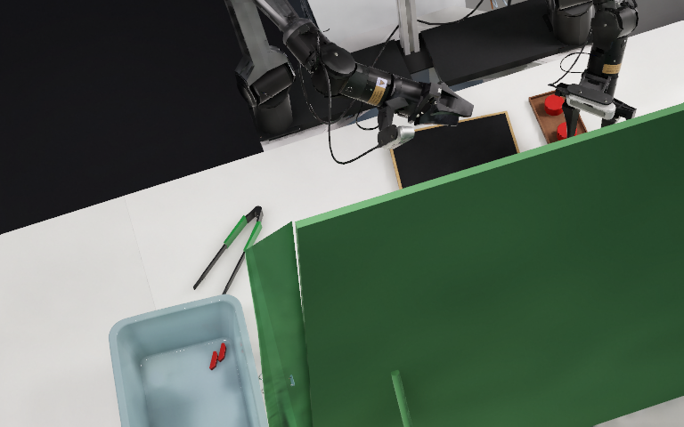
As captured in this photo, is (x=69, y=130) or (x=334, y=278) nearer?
(x=334, y=278)

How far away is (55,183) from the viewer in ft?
12.158

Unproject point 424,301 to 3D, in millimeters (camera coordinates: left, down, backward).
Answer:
(-107, 114, -1891)

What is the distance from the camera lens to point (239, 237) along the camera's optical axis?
2.649 meters

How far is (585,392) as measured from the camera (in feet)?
7.421

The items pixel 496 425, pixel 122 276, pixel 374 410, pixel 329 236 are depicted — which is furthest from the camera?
pixel 122 276

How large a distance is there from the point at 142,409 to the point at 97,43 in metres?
1.740

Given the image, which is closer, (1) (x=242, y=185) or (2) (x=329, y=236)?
(2) (x=329, y=236)

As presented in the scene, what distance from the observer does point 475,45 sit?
2.824 m

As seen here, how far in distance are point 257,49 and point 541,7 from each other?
0.613 meters

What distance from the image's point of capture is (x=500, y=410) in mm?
2222

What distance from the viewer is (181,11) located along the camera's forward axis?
13.088 ft

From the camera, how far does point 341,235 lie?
1.713m

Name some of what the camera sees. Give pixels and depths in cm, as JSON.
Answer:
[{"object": "green cloth", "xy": [278, 342], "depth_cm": 185.4}]

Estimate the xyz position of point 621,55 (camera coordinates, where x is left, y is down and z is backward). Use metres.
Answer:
(-0.478, -0.271, -2.502)

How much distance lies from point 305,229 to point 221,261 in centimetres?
96.4

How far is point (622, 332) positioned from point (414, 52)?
90.5 cm

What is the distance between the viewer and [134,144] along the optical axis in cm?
374.9
